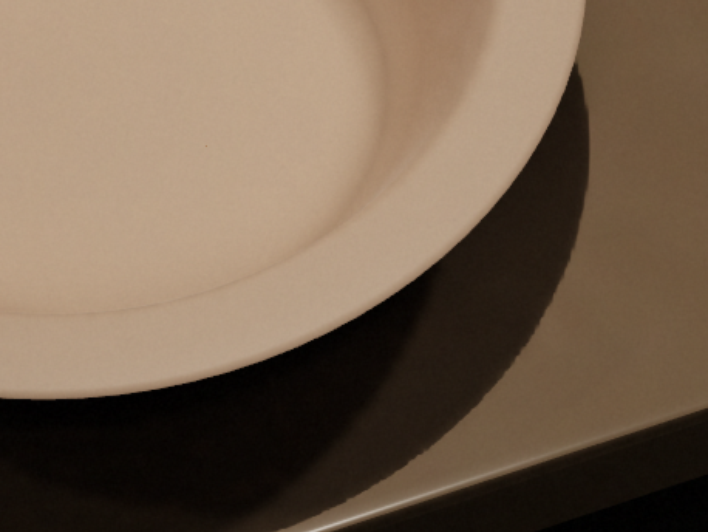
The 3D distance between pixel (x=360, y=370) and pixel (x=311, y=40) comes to 2.6 inches.
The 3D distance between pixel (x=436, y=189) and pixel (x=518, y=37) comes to 1.2 inches.
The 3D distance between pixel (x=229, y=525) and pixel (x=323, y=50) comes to 3.6 inches.
